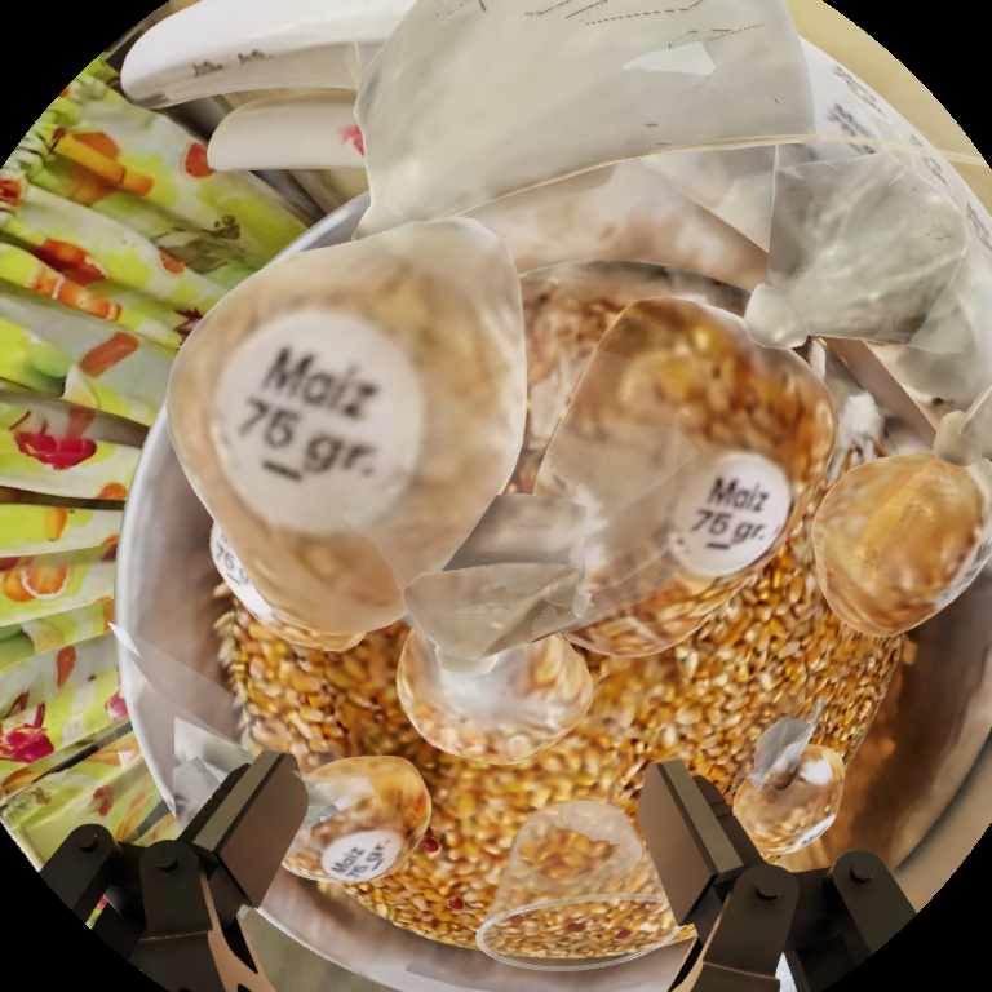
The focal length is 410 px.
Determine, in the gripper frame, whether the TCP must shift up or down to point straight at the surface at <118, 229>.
up
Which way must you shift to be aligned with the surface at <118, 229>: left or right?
left
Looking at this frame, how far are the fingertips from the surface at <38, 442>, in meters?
roughly 0.35 meters
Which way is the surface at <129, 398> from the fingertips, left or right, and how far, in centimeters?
28 centimeters left
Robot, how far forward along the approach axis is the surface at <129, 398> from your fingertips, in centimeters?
roughly 15 centimeters
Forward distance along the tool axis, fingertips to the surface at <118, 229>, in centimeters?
roughly 9 centimeters
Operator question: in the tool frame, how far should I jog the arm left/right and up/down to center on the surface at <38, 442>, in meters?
0.32 meters left, 0.10 meters up
